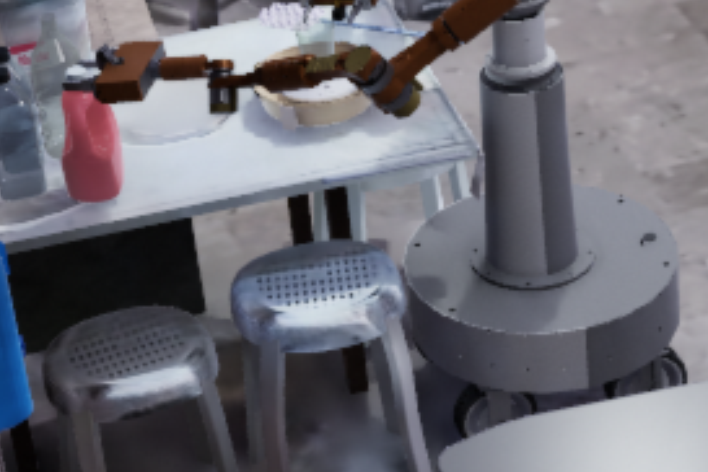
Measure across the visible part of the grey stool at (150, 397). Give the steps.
Physical size ≈ 30.2 cm
Opposite edges: (57, 415), (214, 386)
Size in the image = √((214 - 57)² + (415 - 386)²) = 160 px
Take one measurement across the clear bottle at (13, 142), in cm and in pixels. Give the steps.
Physical size ≈ 23.0 cm
Opposite edges: (2, 85), (25, 199)
Size in the image = √((25 - 2)² + (199 - 85)²) = 116 px
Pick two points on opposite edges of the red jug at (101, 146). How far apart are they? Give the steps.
Physical size ≈ 10.5 cm
Opposite edges: (65, 146), (121, 146)
Size in the image = 121 - 65 = 56 px
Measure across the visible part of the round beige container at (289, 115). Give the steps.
Physical size ≈ 18.3 cm
Opposite edges: (264, 107), (360, 112)
Size in the image = √((360 - 264)² + (112 - 107)²) = 96 px
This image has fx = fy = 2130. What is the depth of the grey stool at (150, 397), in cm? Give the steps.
Depth = focal length · physical size / size in the image = 2130 · 30.2 / 160 = 402.0 cm
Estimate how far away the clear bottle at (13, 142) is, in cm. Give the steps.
Depth = focal length · physical size / size in the image = 2130 · 23.0 / 116 = 422.3 cm
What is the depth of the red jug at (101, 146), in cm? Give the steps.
Depth = focal length · physical size / size in the image = 2130 · 10.5 / 56 = 399.4 cm
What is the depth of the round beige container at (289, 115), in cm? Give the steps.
Depth = focal length · physical size / size in the image = 2130 · 18.3 / 96 = 406.0 cm
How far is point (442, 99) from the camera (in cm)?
413.0
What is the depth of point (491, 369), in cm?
412.4
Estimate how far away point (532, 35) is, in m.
3.979
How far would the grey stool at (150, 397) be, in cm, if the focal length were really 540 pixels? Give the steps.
Depth = focal length · physical size / size in the image = 540 · 30.2 / 160 = 101.9 cm
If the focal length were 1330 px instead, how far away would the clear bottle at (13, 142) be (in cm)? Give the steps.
Depth = focal length · physical size / size in the image = 1330 · 23.0 / 116 = 263.7 cm
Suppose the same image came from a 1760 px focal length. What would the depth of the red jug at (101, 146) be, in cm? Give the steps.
Depth = focal length · physical size / size in the image = 1760 · 10.5 / 56 = 330.0 cm
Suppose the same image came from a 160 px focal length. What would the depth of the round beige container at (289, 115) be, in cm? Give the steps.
Depth = focal length · physical size / size in the image = 160 · 18.3 / 96 = 30.5 cm
